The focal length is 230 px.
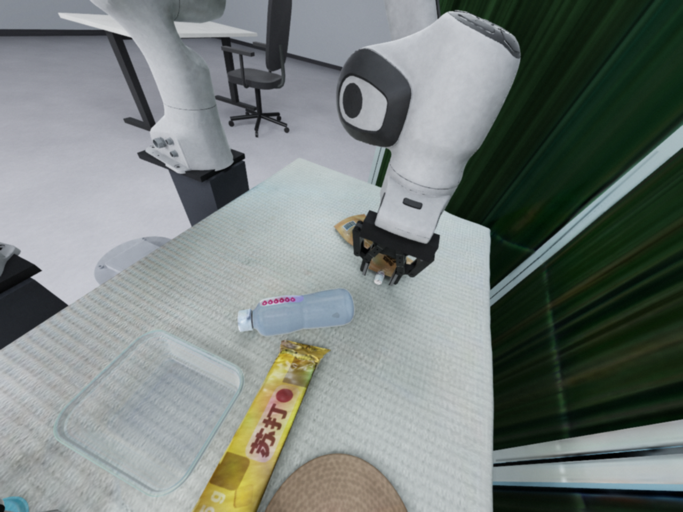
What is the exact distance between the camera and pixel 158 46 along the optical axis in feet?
1.427

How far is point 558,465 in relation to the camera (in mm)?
368

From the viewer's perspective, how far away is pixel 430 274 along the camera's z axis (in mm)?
492

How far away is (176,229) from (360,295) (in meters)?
1.469

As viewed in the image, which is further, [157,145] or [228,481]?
[157,145]

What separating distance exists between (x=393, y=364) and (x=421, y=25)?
1.480 ft

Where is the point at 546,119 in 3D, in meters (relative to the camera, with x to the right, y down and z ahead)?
(0.595, -0.397, 0.681)

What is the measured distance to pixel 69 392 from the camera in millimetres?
275

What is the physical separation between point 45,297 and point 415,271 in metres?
0.607

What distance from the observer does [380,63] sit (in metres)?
0.229

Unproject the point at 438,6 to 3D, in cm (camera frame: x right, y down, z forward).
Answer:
(11.9, -30.6, 28.8)

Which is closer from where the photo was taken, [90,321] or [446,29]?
[446,29]

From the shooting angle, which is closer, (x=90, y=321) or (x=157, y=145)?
(x=90, y=321)

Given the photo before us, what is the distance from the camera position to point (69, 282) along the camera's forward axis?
1.110m

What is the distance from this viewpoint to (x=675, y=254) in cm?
38.8

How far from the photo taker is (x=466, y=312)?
1.440ft

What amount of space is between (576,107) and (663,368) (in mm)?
651
